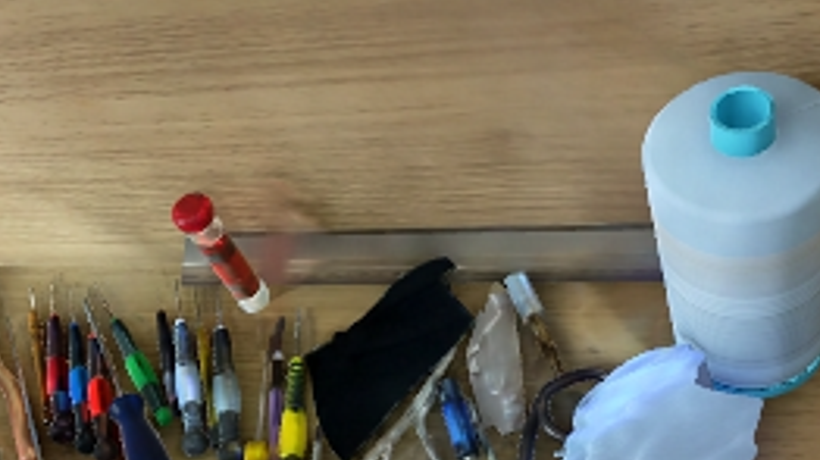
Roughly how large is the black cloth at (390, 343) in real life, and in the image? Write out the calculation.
True size: about 10.9 cm
Edge pixels: (316, 418), (450, 284)
Size in the image = sqrt((450 - 316)^2 + (418 - 284)^2) = 190 px
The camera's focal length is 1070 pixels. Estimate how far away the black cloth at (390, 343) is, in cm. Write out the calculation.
Distance from the camera = focal length * true size / size in the image = 1070 * 10.9 / 190 = 61.4 cm
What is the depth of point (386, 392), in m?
0.597
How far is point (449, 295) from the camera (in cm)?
61.9
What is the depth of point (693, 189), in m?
0.430
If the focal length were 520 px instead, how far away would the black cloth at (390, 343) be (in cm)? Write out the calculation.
Distance from the camera = focal length * true size / size in the image = 520 * 10.9 / 190 = 29.8 cm
